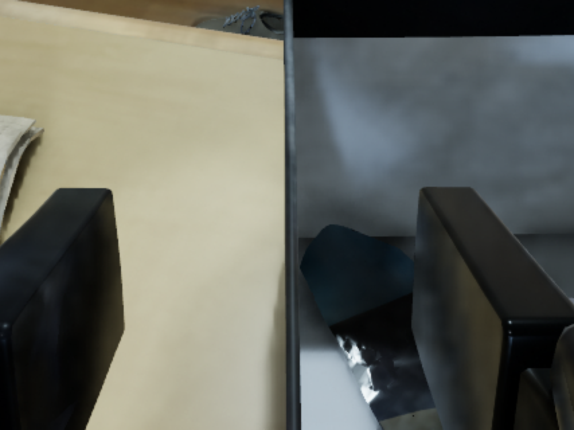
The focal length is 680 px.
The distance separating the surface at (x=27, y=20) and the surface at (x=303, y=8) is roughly 22.7 cm.
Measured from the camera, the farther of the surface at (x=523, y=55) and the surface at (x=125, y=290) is the surface at (x=125, y=290).
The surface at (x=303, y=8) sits 17.9 cm from the camera.
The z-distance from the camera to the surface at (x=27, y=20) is 35.1 cm.
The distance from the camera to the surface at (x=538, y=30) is 18.5 cm.
